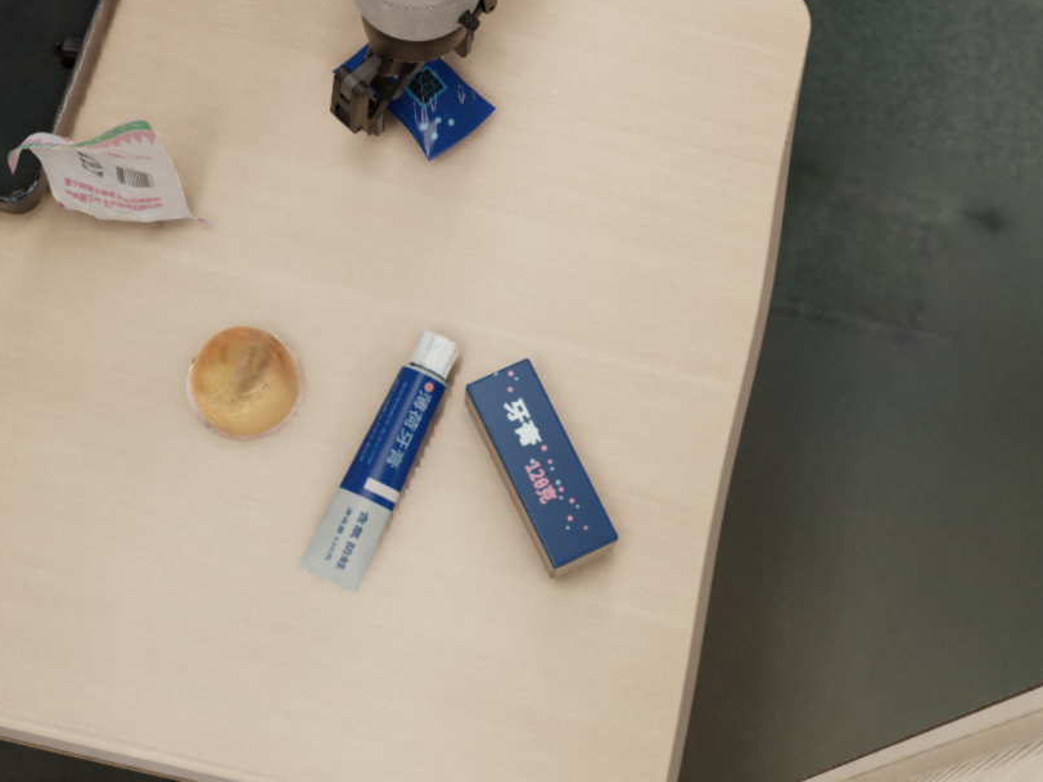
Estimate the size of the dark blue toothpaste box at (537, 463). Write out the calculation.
Real size ~ 14.6 cm
Endpoints: (492, 373), (586, 562)
Size in the image = sqrt((586 - 492)**2 + (562 - 373)**2) = 211 px
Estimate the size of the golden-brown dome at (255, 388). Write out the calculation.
Real size ~ 8.3 cm
Endpoints: (194, 358), (297, 410)
Size in the image = sqrt((297 - 194)**2 + (410 - 358)**2) = 115 px
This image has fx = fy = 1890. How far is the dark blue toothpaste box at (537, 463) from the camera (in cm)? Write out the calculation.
Depth = focal length * real size / size in the image = 1890 * 14.6 / 211 = 130.8 cm
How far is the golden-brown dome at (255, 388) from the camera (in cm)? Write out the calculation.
Depth = focal length * real size / size in the image = 1890 * 8.3 / 115 = 136.4 cm
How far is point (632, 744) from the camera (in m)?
1.285
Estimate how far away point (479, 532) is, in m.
1.325
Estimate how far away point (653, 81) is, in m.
1.451
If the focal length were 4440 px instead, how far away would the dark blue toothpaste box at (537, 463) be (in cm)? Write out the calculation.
Depth = focal length * real size / size in the image = 4440 * 14.6 / 211 = 307.2 cm
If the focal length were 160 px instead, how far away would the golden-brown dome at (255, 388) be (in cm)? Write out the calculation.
Depth = focal length * real size / size in the image = 160 * 8.3 / 115 = 11.5 cm
